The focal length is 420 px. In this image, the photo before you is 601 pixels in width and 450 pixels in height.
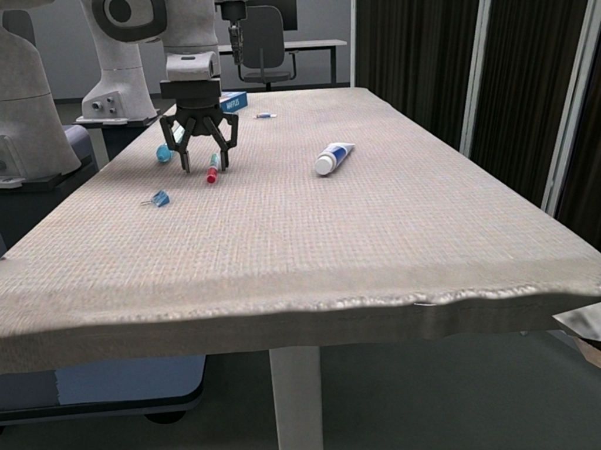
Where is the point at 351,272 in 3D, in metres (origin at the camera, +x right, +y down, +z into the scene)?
(0.055, 0.051, 0.457)

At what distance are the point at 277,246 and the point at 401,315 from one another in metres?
0.173

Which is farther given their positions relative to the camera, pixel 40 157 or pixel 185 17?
pixel 40 157

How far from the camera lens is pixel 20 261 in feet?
1.678

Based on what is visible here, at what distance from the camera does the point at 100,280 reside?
0.464 meters

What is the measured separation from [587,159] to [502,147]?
15.45 inches

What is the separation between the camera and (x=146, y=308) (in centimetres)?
41.4

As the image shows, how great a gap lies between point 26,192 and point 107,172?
0.141m

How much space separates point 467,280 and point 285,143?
1.980 feet

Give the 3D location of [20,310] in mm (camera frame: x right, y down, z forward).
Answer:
(-280, 86, 420)

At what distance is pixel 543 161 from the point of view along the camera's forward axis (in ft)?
4.065

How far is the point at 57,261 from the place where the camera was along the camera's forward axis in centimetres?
50.9

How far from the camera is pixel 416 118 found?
1.820 metres

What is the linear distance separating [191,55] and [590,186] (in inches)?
41.06

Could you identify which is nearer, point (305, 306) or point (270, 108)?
point (305, 306)

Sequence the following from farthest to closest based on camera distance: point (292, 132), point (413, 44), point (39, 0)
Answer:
point (413, 44), point (292, 132), point (39, 0)

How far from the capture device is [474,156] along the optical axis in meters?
1.681

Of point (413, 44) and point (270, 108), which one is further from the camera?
point (413, 44)

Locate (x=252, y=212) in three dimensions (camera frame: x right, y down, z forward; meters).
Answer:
(-0.069, -0.017, 0.611)

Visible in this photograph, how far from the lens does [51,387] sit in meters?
0.983

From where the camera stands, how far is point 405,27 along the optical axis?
170.8 centimetres

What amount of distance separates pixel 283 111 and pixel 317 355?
2.736 feet

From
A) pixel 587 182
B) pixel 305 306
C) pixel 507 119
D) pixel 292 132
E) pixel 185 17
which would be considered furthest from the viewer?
pixel 507 119
